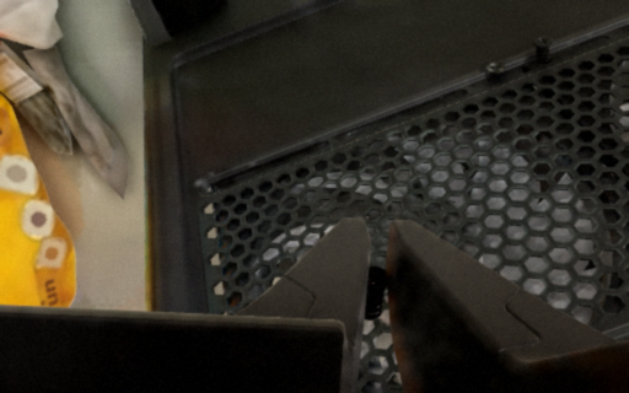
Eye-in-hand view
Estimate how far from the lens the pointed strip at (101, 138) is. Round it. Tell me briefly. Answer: Roughly 34 cm from the viewpoint.
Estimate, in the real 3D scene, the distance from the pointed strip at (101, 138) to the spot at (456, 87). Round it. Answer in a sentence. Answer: It comes to 22 cm.
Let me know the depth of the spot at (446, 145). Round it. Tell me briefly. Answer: 21 cm.
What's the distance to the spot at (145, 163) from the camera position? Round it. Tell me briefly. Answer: Looks like 22 cm.
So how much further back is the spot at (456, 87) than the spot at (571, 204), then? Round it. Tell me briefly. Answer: Roughly 5 cm farther from the camera.
